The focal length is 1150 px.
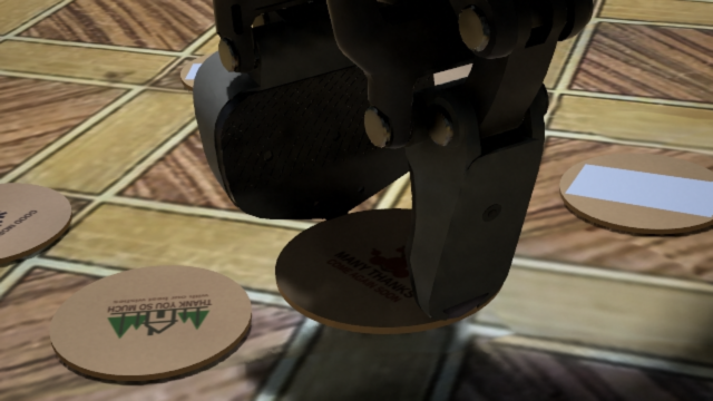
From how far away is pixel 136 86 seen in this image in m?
0.467

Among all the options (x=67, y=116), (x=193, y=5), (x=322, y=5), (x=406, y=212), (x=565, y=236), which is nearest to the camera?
(x=322, y=5)

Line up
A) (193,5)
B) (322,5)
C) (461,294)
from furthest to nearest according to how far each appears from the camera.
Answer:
(193,5), (322,5), (461,294)

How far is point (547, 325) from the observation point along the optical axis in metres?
0.304

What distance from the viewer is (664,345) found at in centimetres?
29.4

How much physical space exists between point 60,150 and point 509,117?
0.791 feet

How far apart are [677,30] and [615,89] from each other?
0.078 metres

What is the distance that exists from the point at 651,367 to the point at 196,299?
4.79 inches

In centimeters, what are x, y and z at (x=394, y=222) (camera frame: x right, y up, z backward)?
(1.0, -0.5, -28.5)

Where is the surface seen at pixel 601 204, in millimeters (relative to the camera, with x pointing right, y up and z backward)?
(76, -1, -358)

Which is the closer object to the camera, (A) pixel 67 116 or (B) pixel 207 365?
(B) pixel 207 365

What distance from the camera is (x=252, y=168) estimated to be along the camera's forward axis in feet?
0.874

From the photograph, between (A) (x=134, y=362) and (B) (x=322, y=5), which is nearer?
(B) (x=322, y=5)

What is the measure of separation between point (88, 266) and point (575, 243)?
144mm

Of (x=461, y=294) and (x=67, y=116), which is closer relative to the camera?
(x=461, y=294)

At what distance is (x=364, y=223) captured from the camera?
0.935ft

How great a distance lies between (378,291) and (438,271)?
0.030m

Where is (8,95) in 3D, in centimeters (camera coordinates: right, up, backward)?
(-14.0, 4.2, -46.2)

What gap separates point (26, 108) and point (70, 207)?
9.9 centimetres

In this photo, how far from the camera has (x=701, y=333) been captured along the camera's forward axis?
29.8 cm

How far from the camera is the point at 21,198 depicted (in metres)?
0.373

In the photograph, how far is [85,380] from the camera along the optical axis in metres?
0.288

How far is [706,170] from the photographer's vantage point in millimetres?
376
